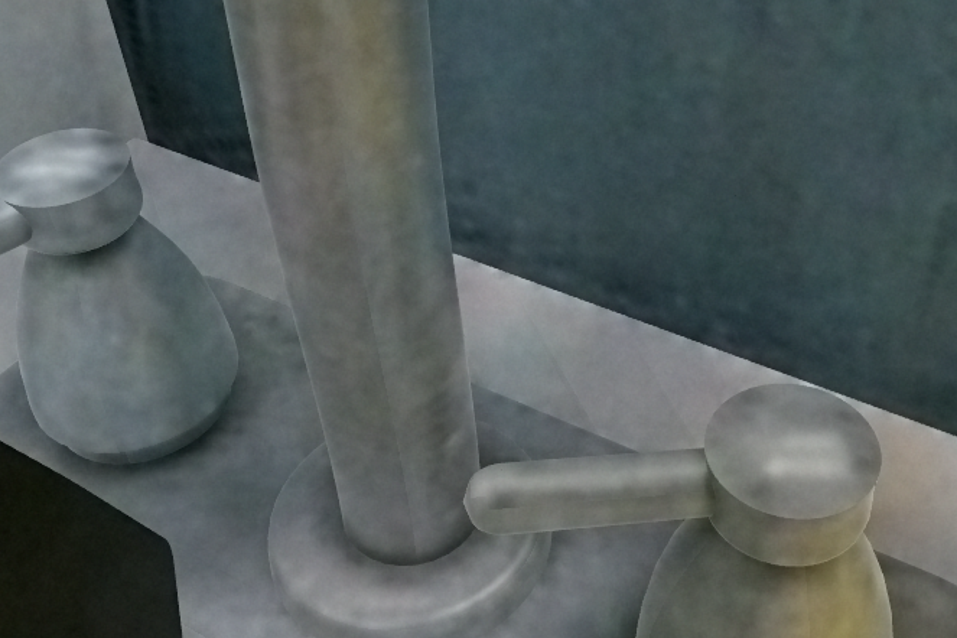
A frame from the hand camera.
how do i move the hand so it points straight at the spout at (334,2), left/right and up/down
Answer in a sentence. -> Translate 22 mm left and 40 mm up.
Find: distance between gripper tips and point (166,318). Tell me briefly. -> About 97 mm.
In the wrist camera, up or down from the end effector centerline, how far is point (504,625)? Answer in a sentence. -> Shift 41 mm down to line up.
